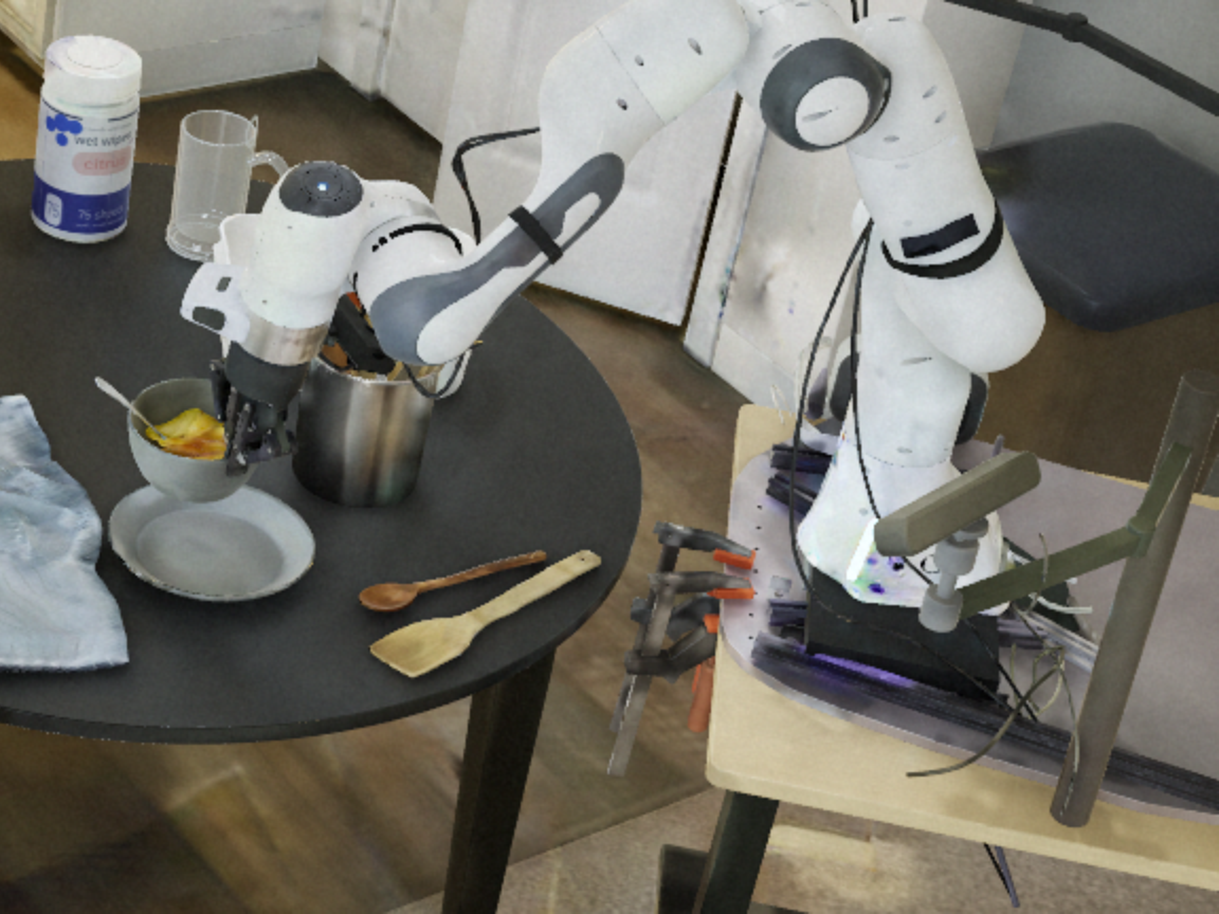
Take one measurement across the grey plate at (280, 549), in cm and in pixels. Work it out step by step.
Physical size: about 20.2 cm
Opposite edges: (110, 542), (315, 542)
Size in pixels = 315 - 110 = 205 px
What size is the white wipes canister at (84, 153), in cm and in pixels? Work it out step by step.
Physical size: about 23.1 cm
Opposite edges: (77, 240), (95, 36)
Size in pixels = sqrt((95 - 77)^2 + (240 - 36)^2) = 205 px
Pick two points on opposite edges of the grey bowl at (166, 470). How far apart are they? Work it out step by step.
Physical size: about 11.0 cm
Opposite edges: (131, 446), (238, 489)
Size in pixels = sqrt((238 - 131)^2 + (489 - 446)^2) = 115 px
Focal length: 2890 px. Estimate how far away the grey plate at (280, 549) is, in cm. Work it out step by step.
Distance = focal length * physical size / size in pixels = 2890 * 20.2 / 205 = 284.8 cm
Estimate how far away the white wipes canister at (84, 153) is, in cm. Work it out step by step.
Distance = focal length * physical size / size in pixels = 2890 * 23.1 / 205 = 325.7 cm
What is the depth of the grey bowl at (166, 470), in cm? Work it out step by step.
Distance = focal length * physical size / size in pixels = 2890 * 11.0 / 115 = 276.4 cm
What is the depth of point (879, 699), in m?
2.808
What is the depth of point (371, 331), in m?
2.641
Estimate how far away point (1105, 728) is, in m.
2.642
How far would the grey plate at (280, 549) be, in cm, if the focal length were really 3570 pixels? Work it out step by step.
Distance = focal length * physical size / size in pixels = 3570 * 20.2 / 205 = 351.8 cm
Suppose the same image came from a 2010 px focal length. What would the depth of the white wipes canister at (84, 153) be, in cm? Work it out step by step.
Distance = focal length * physical size / size in pixels = 2010 * 23.1 / 205 = 226.5 cm
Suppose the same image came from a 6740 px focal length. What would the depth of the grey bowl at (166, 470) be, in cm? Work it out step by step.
Distance = focal length * physical size / size in pixels = 6740 * 11.0 / 115 = 644.7 cm
